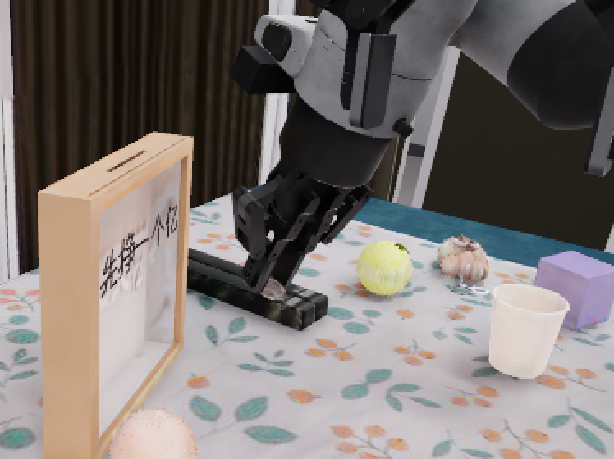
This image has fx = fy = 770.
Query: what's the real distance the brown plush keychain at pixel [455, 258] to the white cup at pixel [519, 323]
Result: That's roughly 25.9 cm.
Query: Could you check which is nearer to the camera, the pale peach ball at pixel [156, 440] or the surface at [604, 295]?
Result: It looks like the pale peach ball at pixel [156, 440] is nearer.
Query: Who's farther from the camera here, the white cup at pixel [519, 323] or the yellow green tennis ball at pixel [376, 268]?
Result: The yellow green tennis ball is the more distant one.
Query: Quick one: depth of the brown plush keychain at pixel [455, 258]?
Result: Maybe 102.5 cm.
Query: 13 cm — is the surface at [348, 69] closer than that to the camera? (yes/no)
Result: No.
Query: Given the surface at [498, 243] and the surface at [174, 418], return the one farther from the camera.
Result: The farther one is the surface at [498, 243].
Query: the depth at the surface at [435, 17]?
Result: Roughly 46.5 cm.
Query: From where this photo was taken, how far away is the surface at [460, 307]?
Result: Looks like 95.6 cm.
